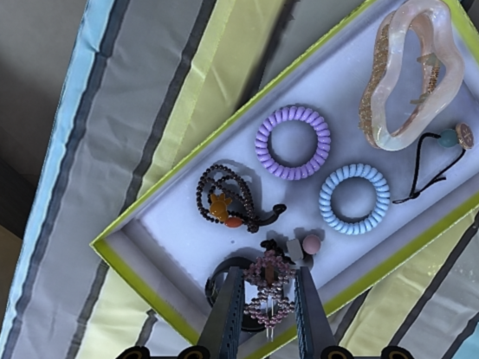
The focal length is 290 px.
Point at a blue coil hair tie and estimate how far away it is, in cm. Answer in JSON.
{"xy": [380, 201], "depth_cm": 22.3}
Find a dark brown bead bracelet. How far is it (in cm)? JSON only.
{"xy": [251, 221], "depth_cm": 22.1}
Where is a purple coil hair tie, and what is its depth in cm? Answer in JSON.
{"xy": [287, 173], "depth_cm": 21.6}
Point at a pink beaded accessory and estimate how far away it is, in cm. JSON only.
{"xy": [269, 280], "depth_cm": 16.0}
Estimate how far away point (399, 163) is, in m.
0.225
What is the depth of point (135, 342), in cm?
26.0
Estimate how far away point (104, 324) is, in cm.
25.5
